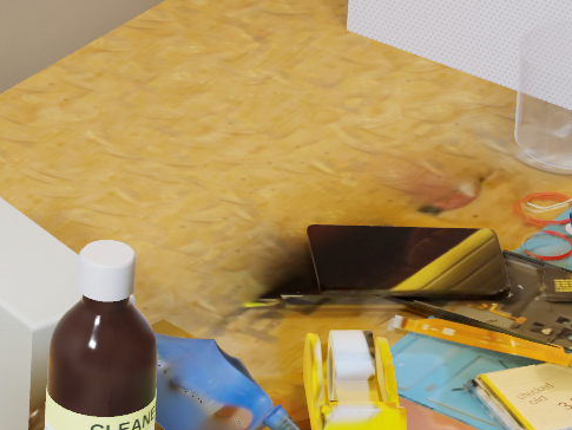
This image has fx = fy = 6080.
- camera-to-dark glossy phone cover located at x=431, y=259 distance: 3.40 m
- the spot at pixel x=337, y=415 ↔ the dark glossy phone cover located at x=431, y=259 distance: 0.23 m
- distance camera to the spot at pixel x=195, y=427: 3.19 m
- estimated depth of the spot at pixel x=185, y=360: 3.19 m
- the spot at pixel x=185, y=360 to the spot at pixel x=252, y=412 straight line: 0.04 m
- lens-to-spot at pixel x=549, y=402 distance: 3.28 m
